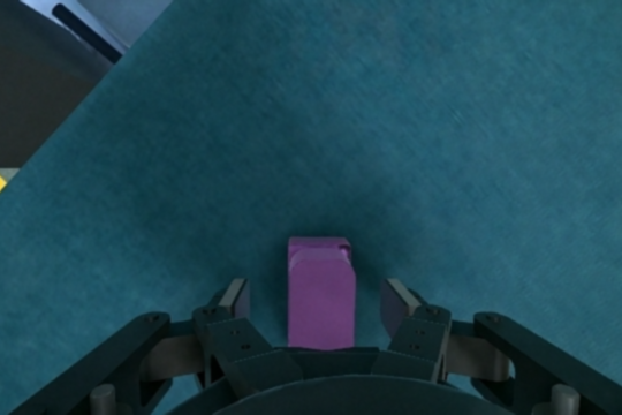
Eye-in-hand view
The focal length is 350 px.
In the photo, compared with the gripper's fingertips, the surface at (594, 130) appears higher.
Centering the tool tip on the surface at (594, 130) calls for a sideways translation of 143 millimeters right.
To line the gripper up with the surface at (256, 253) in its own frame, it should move 31 millimeters left and 19 millimeters up.
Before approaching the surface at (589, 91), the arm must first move 139 millimeters right and 102 millimeters up.
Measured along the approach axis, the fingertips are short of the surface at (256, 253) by 17 millimeters.
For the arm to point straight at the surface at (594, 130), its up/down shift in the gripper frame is 82 millimeters up.
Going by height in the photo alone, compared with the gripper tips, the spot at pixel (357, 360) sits lower.
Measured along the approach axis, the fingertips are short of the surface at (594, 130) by 17 millimeters.
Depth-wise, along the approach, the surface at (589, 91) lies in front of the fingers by 17 millimeters.
